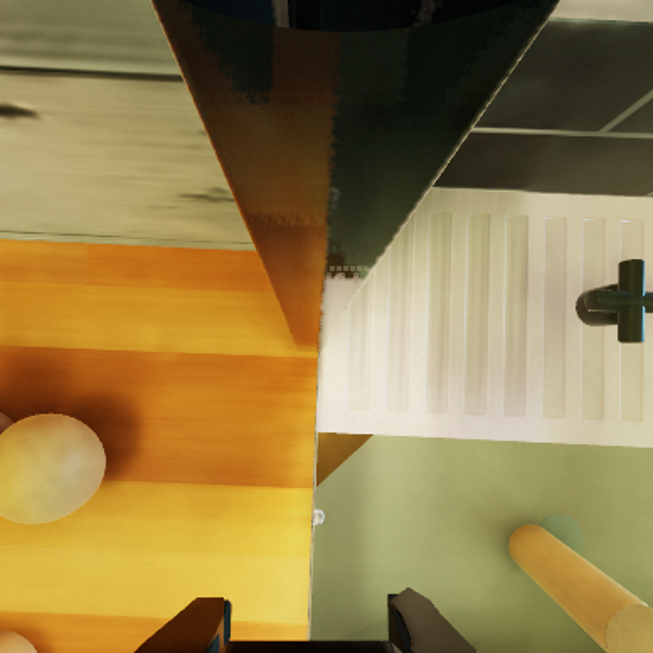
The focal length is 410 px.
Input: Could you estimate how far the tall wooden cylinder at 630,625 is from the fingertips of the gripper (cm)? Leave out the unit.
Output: 16.7
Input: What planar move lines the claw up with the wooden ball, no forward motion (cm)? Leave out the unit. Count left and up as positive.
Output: +9.4, +3.5
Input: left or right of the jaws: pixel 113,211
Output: left
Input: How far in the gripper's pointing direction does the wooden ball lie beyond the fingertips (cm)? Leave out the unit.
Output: 2.2
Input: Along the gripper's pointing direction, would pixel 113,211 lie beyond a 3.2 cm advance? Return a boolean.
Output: false
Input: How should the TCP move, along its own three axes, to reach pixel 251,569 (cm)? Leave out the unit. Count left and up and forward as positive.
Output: +2.5, -1.6, +6.2
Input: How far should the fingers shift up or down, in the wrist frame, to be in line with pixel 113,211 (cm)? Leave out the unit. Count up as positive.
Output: +13.1
